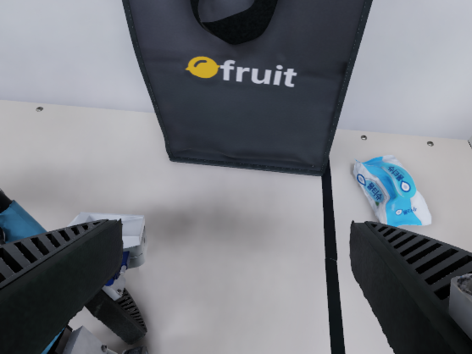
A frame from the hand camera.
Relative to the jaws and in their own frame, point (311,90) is 2.8 inches to the right, 3.5 inches up and 12.1 inches forward.
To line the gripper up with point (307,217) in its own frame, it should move 2.9 inches to the right and 4.5 inches down.
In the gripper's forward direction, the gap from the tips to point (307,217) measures 14.1 inches.
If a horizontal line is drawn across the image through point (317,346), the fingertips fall above it.
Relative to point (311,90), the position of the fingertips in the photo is lower.
